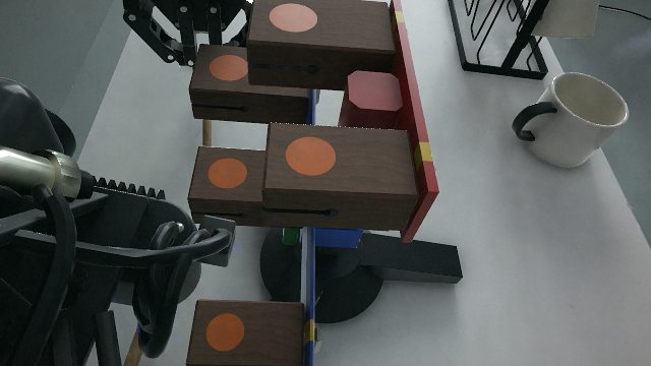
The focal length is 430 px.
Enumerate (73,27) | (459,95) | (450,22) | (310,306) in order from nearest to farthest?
(310,306), (459,95), (450,22), (73,27)

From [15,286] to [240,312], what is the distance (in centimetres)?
15.8

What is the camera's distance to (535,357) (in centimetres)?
38.0

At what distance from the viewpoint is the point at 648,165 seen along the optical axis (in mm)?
1661

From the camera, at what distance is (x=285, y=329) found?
23.5cm

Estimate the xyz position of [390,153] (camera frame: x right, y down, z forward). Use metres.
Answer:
(0.030, -0.014, 0.200)

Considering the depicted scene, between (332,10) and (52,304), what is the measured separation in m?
0.229

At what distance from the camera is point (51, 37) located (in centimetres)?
159.5

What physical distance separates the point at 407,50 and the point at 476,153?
0.312m

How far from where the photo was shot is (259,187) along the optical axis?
11.25 inches

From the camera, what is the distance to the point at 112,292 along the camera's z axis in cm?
10.6

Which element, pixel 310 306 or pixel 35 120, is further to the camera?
pixel 35 120

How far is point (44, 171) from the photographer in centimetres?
9.6

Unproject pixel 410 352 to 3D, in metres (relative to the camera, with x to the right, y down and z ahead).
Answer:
(0.072, 0.143, 0.367)

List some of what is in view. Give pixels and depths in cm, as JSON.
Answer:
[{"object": "short bar", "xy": [374, 89], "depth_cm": 23.2}, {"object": "white cup", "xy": [552, 130], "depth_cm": 49.1}, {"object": "black wire cup rack", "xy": [539, 4], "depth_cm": 52.0}]

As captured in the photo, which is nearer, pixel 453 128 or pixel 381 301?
pixel 381 301

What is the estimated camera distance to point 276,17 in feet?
0.828

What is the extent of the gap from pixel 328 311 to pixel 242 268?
0.282 ft
